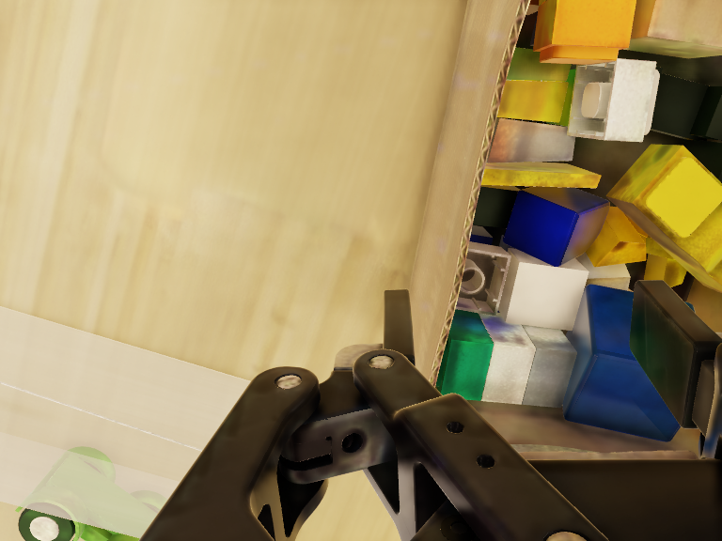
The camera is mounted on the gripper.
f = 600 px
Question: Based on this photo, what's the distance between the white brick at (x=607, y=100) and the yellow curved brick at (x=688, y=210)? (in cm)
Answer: I get 6.0 centimeters.

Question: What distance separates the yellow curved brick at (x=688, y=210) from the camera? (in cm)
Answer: Around 25.8 centimeters.

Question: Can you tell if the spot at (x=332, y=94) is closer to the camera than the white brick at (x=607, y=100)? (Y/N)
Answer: N

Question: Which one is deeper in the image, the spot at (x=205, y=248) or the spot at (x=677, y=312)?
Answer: Probably the spot at (x=205, y=248).

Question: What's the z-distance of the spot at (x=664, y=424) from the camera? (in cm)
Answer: About 26.5 centimeters from the camera.

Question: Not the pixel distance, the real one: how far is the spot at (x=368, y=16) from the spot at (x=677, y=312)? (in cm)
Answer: That's roughly 22.0 centimeters.

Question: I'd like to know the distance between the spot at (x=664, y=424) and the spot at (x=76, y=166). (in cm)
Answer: I get 31.6 centimeters.

